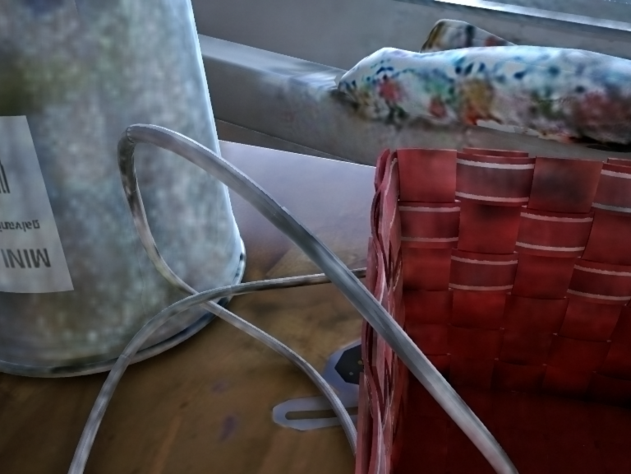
the depth at the white cable at x=472, y=424? No need to be exact.
8 centimetres

the depth at the point at x=242, y=154? No need to be exact.
31 centimetres

the depth at the point at x=494, y=72? No need to be exact.
88 centimetres

the depth at the point at x=450, y=188? No need to be exact.
13 centimetres

the depth at the point at x=365, y=42? No need to be exact.
159 centimetres

the depth at the point at x=269, y=78? No need to be exact.
114 centimetres

What's the straight distance from the point at x=365, y=42 over to the point at x=269, y=78? No need to be exact.
58 centimetres

